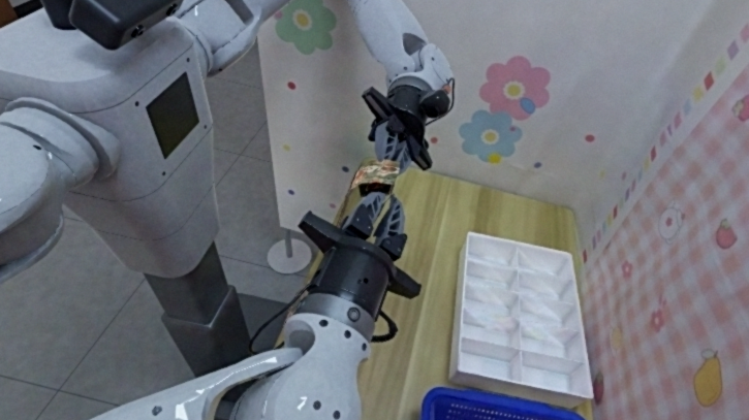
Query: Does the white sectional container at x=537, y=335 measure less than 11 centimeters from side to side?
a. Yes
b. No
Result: b
